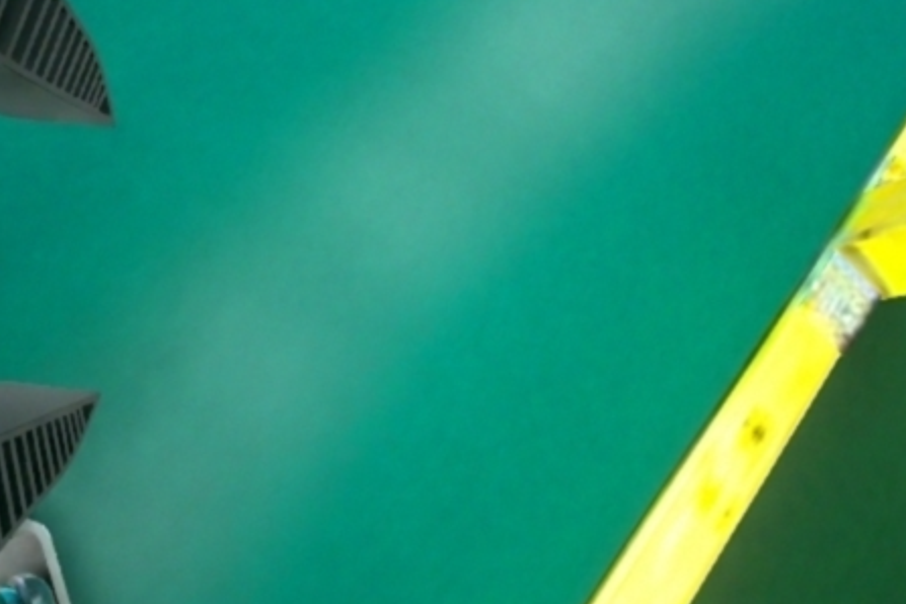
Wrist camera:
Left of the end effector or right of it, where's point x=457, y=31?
Easy: right.
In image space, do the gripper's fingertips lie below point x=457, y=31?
Yes.
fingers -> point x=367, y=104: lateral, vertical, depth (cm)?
Point x=367, y=104 is 5.1cm right, 7.0cm up and 15.3cm forward.
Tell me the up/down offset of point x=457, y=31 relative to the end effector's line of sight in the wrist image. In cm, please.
You need 10.8cm up.
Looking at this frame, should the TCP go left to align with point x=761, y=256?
no
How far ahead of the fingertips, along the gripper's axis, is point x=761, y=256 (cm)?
Still 21.1cm.
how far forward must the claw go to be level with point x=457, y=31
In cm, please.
Point x=457, y=31 is 17.6cm ahead.
